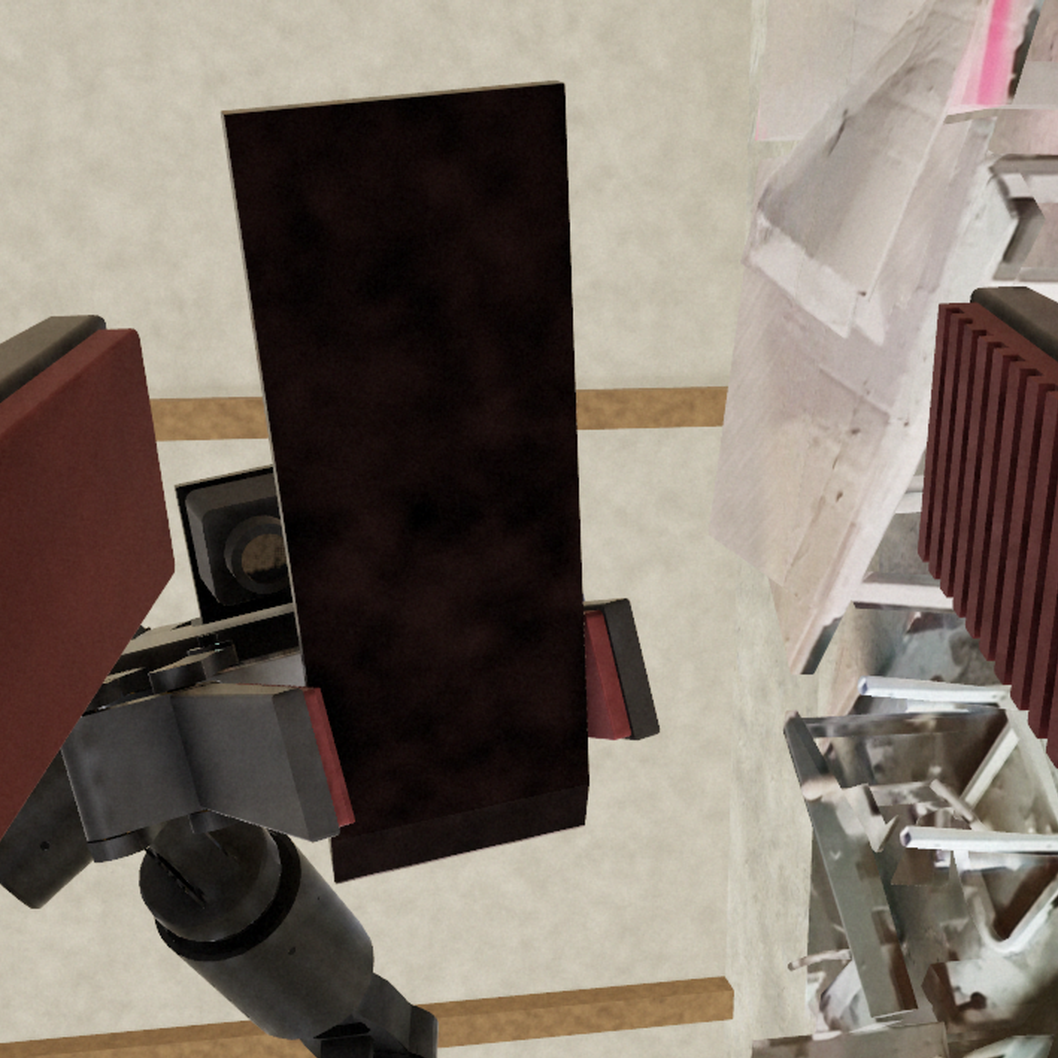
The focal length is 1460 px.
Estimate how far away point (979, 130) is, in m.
1.61
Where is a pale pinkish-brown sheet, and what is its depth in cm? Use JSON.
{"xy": [851, 351], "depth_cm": 197.5}
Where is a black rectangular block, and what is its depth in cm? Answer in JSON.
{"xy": [358, 296], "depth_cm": 19.7}
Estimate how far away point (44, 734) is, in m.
0.09
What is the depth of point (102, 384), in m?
0.11
